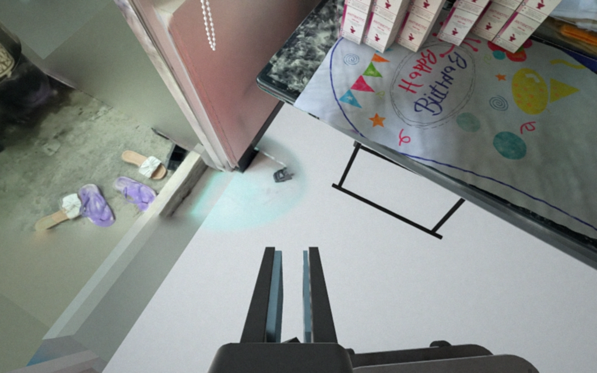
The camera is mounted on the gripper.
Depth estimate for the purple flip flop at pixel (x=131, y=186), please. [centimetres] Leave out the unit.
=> 123.3
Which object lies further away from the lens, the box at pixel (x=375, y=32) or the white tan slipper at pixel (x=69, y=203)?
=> white tan slipper
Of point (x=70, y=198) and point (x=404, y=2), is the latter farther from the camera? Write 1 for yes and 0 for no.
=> 0
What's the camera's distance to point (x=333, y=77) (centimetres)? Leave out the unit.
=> 75.0
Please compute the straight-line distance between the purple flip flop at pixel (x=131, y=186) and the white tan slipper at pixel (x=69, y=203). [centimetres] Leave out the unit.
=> 25.0
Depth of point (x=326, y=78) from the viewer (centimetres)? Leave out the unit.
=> 74.8
